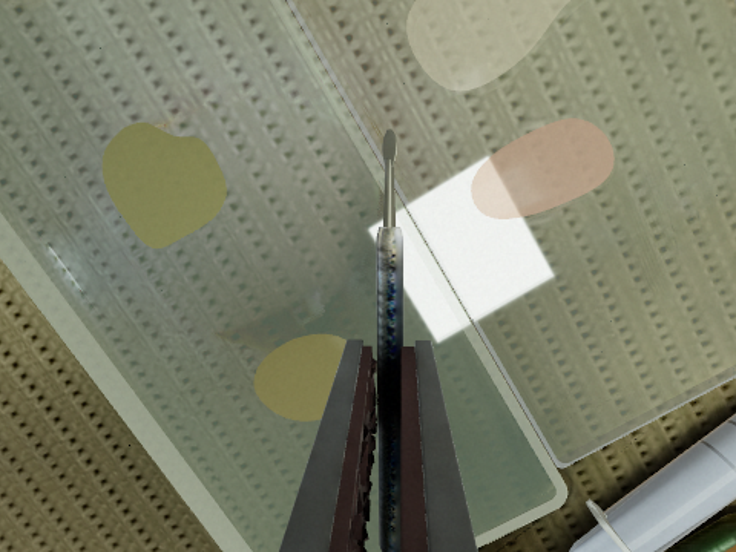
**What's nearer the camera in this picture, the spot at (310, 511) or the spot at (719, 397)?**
The spot at (310, 511).

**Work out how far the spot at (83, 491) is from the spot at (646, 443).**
17 cm.

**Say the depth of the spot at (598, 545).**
11 cm.

